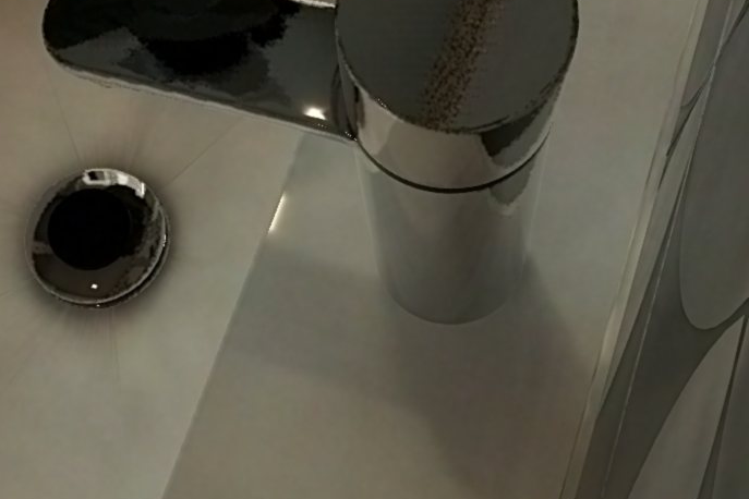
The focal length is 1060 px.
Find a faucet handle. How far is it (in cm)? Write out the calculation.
Location: (494, 19)
Edge pixels: (334, 16), (578, 16)
Span in the image = 578 - 334 = 244 px
Real span ~ 5.1 cm
Depth = focal length * real span / span in the image = 1060 * 5.1 / 244 = 22.2 cm
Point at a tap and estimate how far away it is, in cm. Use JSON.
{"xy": [433, 253], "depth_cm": 28.9}
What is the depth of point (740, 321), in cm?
17.1
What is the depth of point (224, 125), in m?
0.527
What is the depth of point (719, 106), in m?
0.271
